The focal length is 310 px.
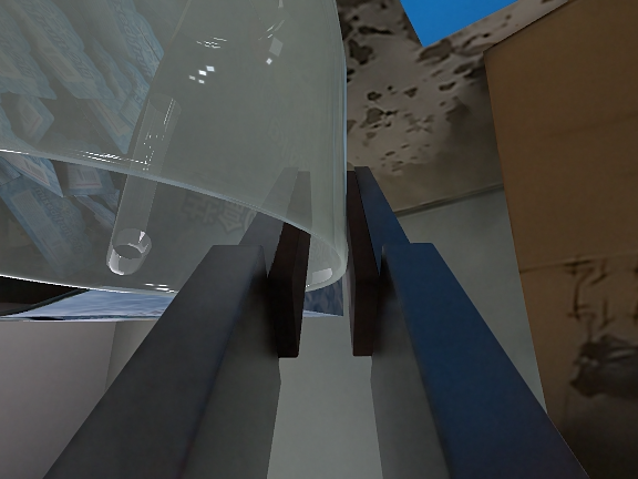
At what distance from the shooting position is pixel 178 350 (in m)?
0.02

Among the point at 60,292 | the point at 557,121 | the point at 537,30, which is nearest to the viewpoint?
the point at 557,121

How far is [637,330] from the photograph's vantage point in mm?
239

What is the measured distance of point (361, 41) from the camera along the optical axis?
0.39 meters

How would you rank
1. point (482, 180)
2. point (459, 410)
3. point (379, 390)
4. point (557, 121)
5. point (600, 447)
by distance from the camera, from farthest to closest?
point (482, 180) > point (557, 121) > point (600, 447) > point (379, 390) > point (459, 410)

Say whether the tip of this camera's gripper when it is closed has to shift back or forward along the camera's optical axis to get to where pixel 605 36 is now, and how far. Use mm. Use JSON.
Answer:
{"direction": "forward", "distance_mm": 216}

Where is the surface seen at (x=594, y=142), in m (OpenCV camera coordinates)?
(0.263, -0.093, 0.286)

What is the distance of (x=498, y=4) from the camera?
163mm

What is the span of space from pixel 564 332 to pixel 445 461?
13.50 inches

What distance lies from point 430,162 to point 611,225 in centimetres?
44.5

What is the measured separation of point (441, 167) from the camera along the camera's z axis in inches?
27.67

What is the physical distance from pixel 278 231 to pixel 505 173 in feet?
1.22

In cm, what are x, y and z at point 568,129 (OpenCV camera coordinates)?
(25.4, -11.2, 30.5)

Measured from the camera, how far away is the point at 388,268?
33 millimetres

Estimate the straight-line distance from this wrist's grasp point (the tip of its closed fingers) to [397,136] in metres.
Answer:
0.56

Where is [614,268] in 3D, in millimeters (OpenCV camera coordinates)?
(254, 25, 257)

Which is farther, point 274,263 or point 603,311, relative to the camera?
point 603,311

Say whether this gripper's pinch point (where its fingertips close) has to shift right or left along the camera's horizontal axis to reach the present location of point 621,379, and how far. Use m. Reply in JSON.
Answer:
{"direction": "right", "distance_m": 0.242}

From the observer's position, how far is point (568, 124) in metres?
0.31

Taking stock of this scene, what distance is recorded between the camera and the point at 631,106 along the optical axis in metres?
0.27

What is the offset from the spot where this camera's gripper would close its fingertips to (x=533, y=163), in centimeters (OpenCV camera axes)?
(22.7, -7.0, 23.9)

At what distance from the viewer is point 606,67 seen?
0.960ft

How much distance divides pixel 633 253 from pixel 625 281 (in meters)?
0.02

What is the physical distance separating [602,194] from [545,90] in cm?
13.5

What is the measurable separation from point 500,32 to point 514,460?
0.49 meters

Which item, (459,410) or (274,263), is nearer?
(459,410)
